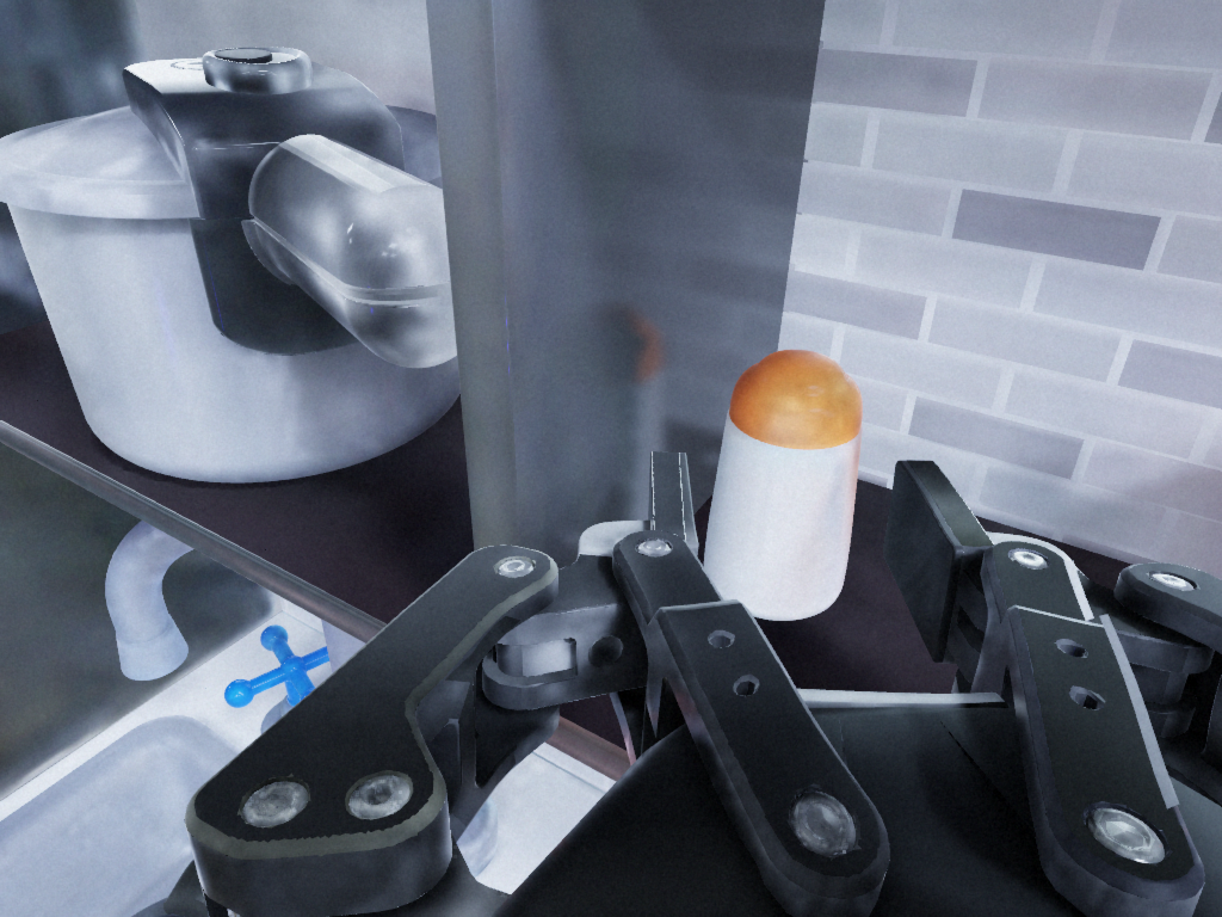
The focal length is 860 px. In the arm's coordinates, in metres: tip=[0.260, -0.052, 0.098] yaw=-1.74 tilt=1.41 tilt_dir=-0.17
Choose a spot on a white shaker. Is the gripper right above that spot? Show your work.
White shaker: at (764, 561)
Spot straight below the gripper: (758, 653)
Gap right in the picture: about 0.000 m
Gap up in the picture: about 0.009 m
Picture right, in the arm's axes = (cos(yaw), sin(yaw)) = (cos(-1.74), sin(-1.74)) = (-0.168, -0.986)
Picture up, in the arm's axes = (-sin(yaw), cos(yaw)) = (0.986, -0.168)
Move = gap right * picture right + gap up * picture up = 0.000 * (-0.168, -0.986) + 0.009 * (0.986, -0.168) = (0.009, -0.002) m
New position = tip + move = (0.260, -0.052) + (0.009, -0.002) = (0.269, -0.054) m
Length of the move = sqrt(0.009^2 + (-0.002)^2) = 0.009 m
Lined up (within 0.02 m)? 0.009 < 0.02, so yes
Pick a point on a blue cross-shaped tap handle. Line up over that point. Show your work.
Blue cross-shaped tap handle: at (238, 696)
Spot straight below the gripper: (758, 653)
Gap right in the picture: about -0.198 m
Gap up in the picture: about 0.115 m (measured in the arm's xy plane; from this camera angle, the point appears below the landing spot)
Picture right, in the arm's axes = (cos(yaw), sin(yaw)) = (cos(-1.74), sin(-1.74)) = (-0.168, -0.986)
Picture up, in the arm's axes = (-sin(yaw), cos(yaw)) = (0.986, -0.168)
Move = gap right * picture right + gap up * picture up = -0.198 * (-0.168, -0.986) + 0.115 * (0.986, -0.168) = (0.147, 0.176) m
New position = tip + move = (0.260, -0.052) + (0.147, 0.176) = (0.407, 0.124) m
Length of the move = sqrt(0.147^2 + 0.176^2) = 0.229 m
Lined up before moving (within 0.02 m)? 0.229 >= 0.02, so no
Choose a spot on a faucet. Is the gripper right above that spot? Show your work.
Faucet: at (143, 642)
Spot straight below the gripper: (758, 653)
Gap right in the picture: about -0.210 m
Gap up in the picture: about 0.087 m
Picture right, in the arm's axes = (cos(yaw), sin(yaw)) = (cos(-1.74), sin(-1.74)) = (-0.168, -0.986)
Picture up, in the arm's axes = (-sin(yaw), cos(yaw)) = (0.986, -0.168)
Move = gap right * picture right + gap up * picture up = -0.210 * (-0.168, -0.986) + 0.087 * (0.986, -0.168) = (0.121, 0.192) m
New position = tip + move = (0.260, -0.052) + (0.121, 0.192) = (0.381, 0.140) m
Length of the move = sqrt(0.121^2 + 0.192^2) = 0.227 m
Lined up (within 0.02 m)? 0.227 >= 0.02, so no
